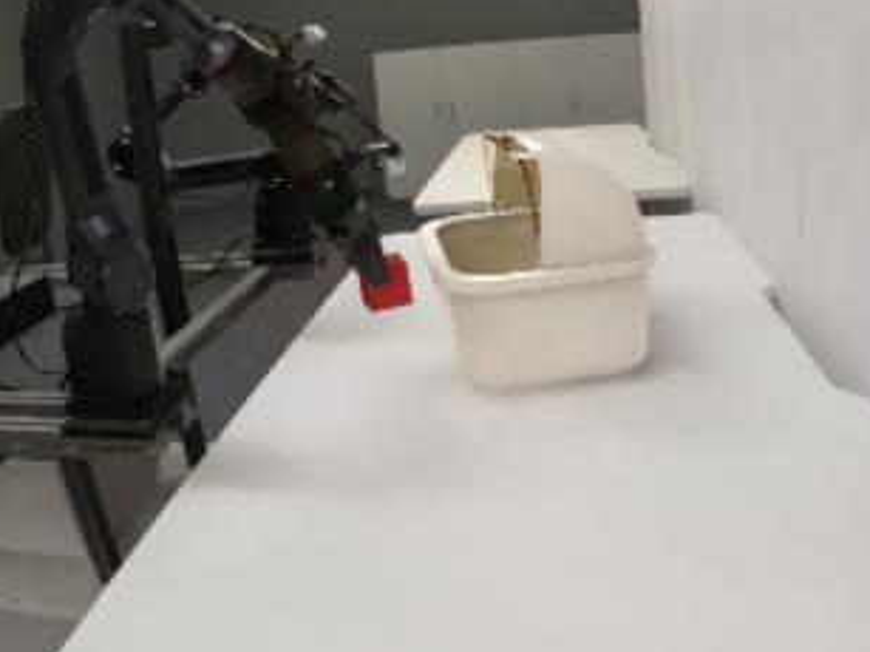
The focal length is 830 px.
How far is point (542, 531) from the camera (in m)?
0.647
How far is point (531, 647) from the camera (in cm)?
50.9
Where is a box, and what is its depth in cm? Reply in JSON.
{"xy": [542, 304], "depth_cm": 89.5}
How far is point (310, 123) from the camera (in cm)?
84.3
